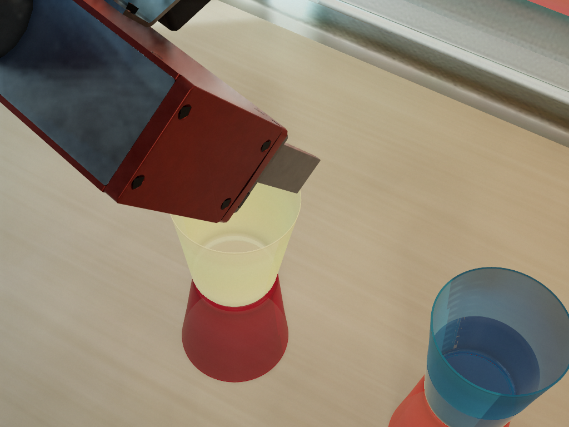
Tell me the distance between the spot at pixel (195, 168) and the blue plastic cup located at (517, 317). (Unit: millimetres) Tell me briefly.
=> Around 289 millimeters.
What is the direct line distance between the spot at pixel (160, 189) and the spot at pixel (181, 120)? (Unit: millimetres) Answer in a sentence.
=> My estimate is 27 millimeters.
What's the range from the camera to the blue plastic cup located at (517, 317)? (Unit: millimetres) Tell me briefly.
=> Approximately 517 millimeters.
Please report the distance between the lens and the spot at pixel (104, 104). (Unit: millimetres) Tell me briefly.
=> 272 millimeters, roughly.
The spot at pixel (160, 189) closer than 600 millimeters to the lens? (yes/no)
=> Yes.
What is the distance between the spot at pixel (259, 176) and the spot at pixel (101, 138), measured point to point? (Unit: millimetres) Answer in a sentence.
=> I'd say 86 millimeters.
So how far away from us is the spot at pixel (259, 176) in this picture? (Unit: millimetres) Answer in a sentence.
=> I'd say 344 millimeters.
